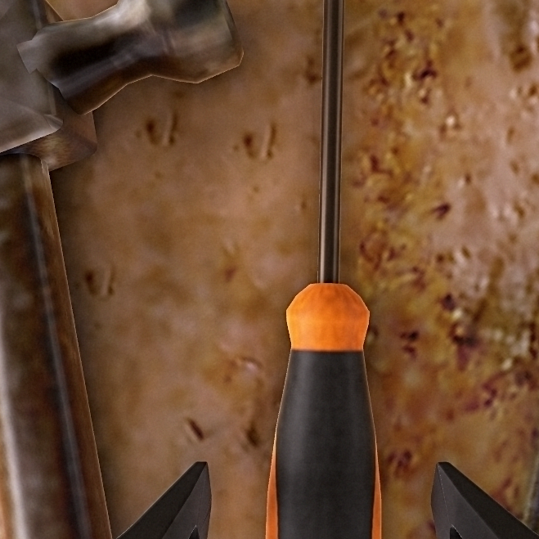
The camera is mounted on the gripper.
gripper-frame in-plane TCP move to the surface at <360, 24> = 0.01 m to the right / 0.11 m up
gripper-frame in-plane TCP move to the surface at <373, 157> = 0.02 m to the right / 0.07 m up
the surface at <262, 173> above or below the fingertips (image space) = above
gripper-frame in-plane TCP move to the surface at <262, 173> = 0.02 m to the left / 0.07 m up
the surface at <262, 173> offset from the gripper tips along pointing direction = 0.05 m
